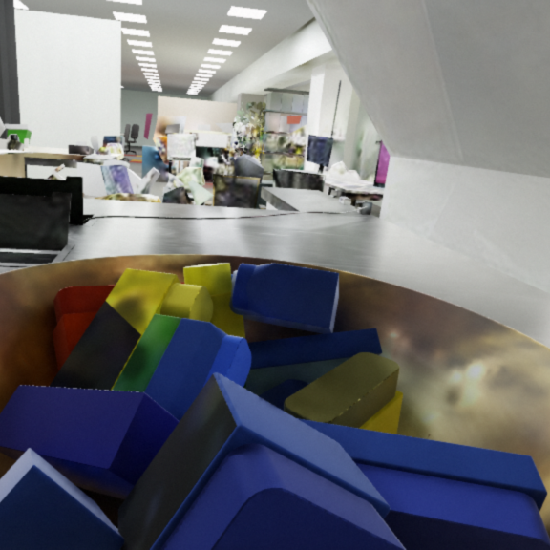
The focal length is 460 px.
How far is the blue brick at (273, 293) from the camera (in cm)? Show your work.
Actual size ≈ 6.5 cm
Edge pixels: (232, 287), (337, 304)
Size in pixels = √((337 − 232)² + (304 − 287)²) = 106 px
Distance from the camera = focal length × actual size / size in pixels = 460 × 6.5 / 106 = 28.2 cm
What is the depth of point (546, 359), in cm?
26.5
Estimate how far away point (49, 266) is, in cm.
33.4
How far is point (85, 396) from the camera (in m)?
0.207
